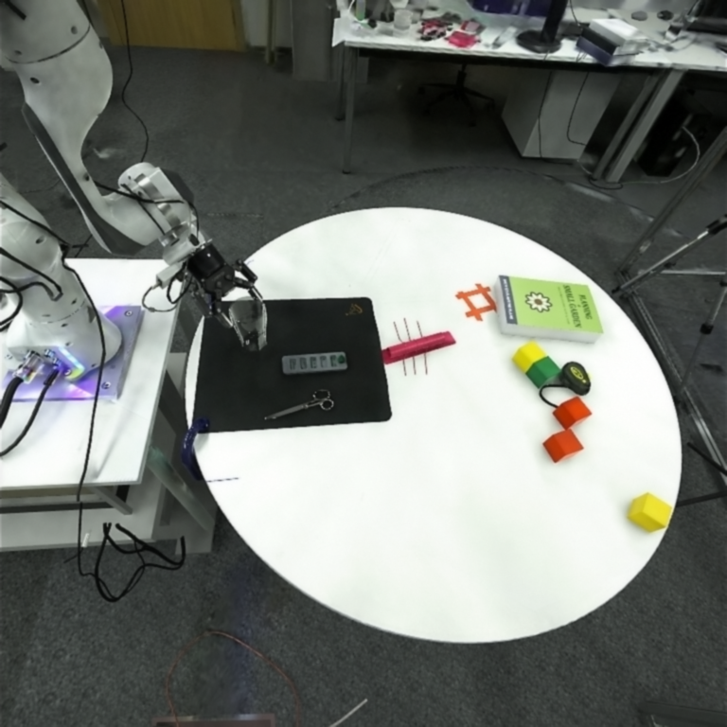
The distance from the camera to the yellow cube located at (522, 360) is 40.9 in.
The estimate for the length of the clear cup located at (250, 335) is 5.0 in.
In this image, the depth of the lone yellow cube located at (643, 510) is roughly 32.7 in.
To fit around the clear cup located at (250, 335), the fingers should spread 2.7 in.
